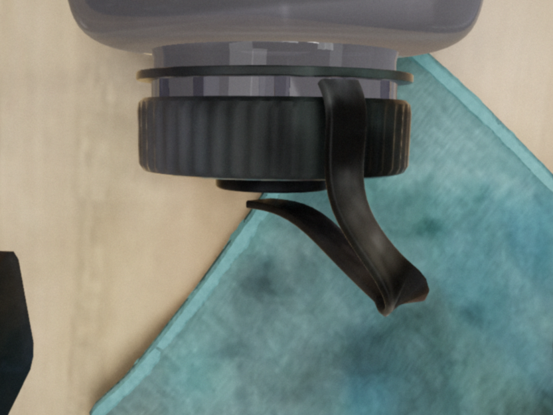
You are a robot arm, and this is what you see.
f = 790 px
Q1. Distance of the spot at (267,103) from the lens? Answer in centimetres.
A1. 15.7 centimeters.

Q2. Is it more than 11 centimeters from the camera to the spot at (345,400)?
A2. Yep.

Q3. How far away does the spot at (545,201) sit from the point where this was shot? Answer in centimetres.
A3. 23.4 centimeters.

